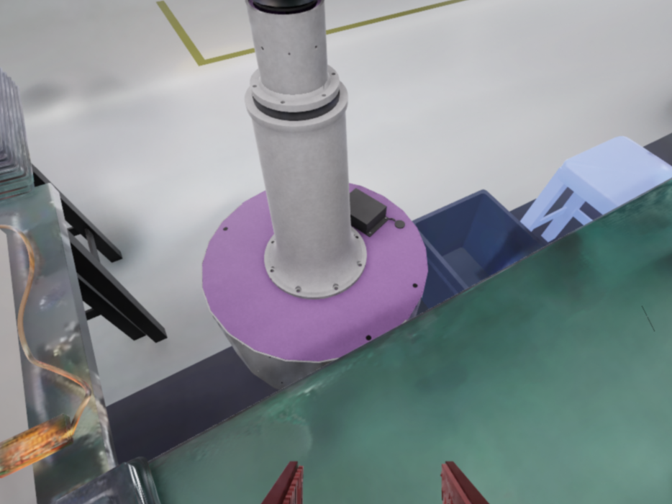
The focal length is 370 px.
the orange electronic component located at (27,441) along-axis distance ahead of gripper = 8.4 inches
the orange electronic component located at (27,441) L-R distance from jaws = left 13.5 inches
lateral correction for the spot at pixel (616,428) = right
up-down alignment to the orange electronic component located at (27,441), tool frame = down 1.7 inches
